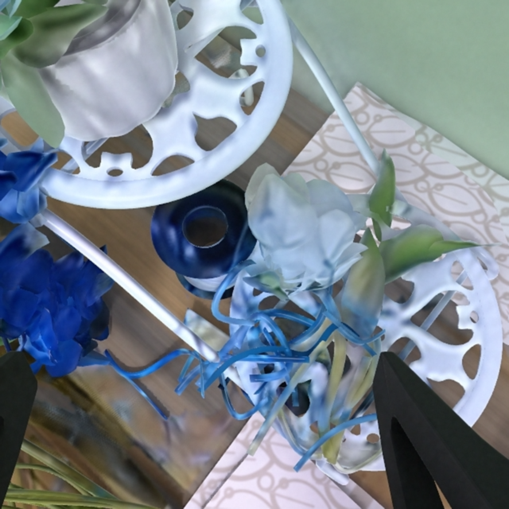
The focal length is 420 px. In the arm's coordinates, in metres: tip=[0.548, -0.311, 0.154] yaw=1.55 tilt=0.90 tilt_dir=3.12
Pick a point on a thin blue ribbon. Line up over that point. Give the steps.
Thin blue ribbon: at (245, 353)
Spot straight below the gripper: (237, 369)
Error right in the picture ≈ 0.007 m
Error up in the picture ≈ 0.012 m
Picture right, in the arm's axes = (cos(yaw), sin(yaw)) = (cos(1.55), sin(1.55)) = (0.021, 1.000)
Picture up, in the arm's axes = (-sin(yaw), cos(yaw)) = (-1.000, 0.021)
Move = error right * picture right + error up * picture up = 0.007 * (0.021, 1.000) + 0.012 * (-1.000, 0.021) = (-0.012, 0.007) m
Target = tip + move = (0.548, -0.311) + (-0.012, 0.007) = (0.536, -0.304) m
Length of the move = sqrt((-0.012)^2 + 0.007^2) = 0.014 m
Lined up before moving (within 0.02 m)? 0.014 < 0.02, so yes
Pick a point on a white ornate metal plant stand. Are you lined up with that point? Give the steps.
White ornate metal plant stand: at (180, 121)
Spot straight below the gripper: (237, 369)
Error right in the picture ≈ -0.033 m
Error up in the picture ≈ 0.148 m
Picture right, in the arm's axes = (cos(yaw), sin(yaw)) = (cos(1.55), sin(1.55)) = (0.021, 1.000)
Picture up, in the arm's axes = (-sin(yaw), cos(yaw)) = (-1.000, 0.021)
Move = error right * picture right + error up * picture up = -0.033 * (0.021, 1.000) + 0.148 * (-1.000, 0.021) = (-0.149, -0.030) m
Target = tip + move = (0.548, -0.311) + (-0.149, -0.030) = (0.399, -0.341) m
Length of the move = sqrt((-0.149)^2 + (-0.030)^2) = 0.152 m
Lined up (within 0.02 m)? 0.152 >= 0.02, so no
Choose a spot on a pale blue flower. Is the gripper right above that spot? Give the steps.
Pale blue flower: at (309, 260)
Spot straight below the gripper: (237, 369)
Error right in the picture ≈ 0.052 m
Error up in the picture ≈ 0.074 m
Picture right, in the arm's axes = (cos(yaw), sin(yaw)) = (cos(1.55), sin(1.55)) = (0.021, 1.000)
Picture up, in the arm's axes = (-sin(yaw), cos(yaw)) = (-1.000, 0.021)
Move = error right * picture right + error up * picture up = 0.052 * (0.021, 1.000) + 0.074 * (-1.000, 0.021) = (-0.073, 0.054) m
Target = tip + move = (0.548, -0.311) + (-0.073, 0.054) = (0.475, -0.257) m
Length of the move = sqrt((-0.073)^2 + 0.054^2) = 0.091 m
Lined up (within 0.02 m)? 0.091 >= 0.02, so no
